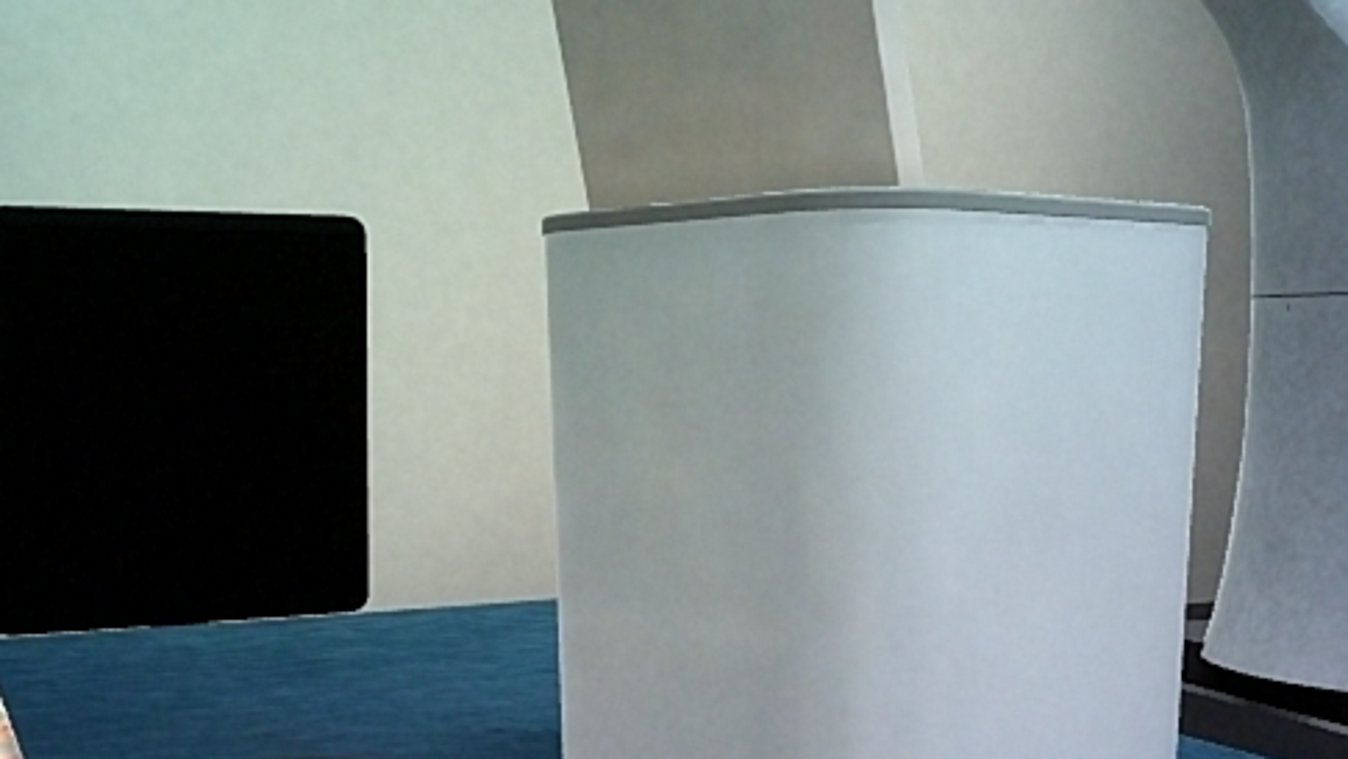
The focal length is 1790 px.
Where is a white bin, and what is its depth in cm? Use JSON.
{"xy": [932, 579], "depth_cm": 40.2}
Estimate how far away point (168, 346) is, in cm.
183.3
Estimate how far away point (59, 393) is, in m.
1.79
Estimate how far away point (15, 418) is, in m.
1.77
